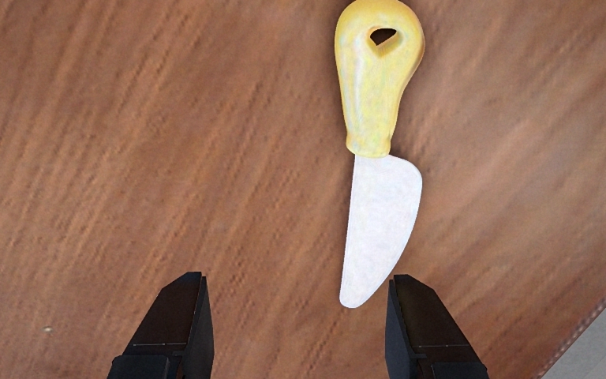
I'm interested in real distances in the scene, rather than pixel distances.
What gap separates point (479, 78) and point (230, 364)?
6.35 inches

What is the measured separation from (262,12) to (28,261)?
0.450 feet

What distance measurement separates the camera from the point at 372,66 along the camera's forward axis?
192 millimetres

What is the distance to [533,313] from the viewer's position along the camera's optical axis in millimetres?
258

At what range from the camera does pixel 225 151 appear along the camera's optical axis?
0.219m

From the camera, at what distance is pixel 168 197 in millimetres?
227

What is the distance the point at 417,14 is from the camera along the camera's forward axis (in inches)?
7.73

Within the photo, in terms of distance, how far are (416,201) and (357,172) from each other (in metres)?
0.026

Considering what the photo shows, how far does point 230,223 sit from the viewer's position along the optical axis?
0.233m

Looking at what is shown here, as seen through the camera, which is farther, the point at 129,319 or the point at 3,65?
the point at 129,319

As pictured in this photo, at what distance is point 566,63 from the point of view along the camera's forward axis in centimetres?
20.5

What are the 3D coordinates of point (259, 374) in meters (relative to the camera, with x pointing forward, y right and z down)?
(0.272, -0.020, 0.084)

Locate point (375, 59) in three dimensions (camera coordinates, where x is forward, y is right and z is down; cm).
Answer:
(19.0, 2.3, -4.1)

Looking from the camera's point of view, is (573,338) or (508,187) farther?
(573,338)

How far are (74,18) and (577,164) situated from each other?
18.5 centimetres

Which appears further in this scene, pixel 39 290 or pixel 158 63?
pixel 39 290

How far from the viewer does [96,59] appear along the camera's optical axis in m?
0.202

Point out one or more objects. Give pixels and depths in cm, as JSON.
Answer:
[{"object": "toy knife", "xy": [383, 82], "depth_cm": 19.5}]
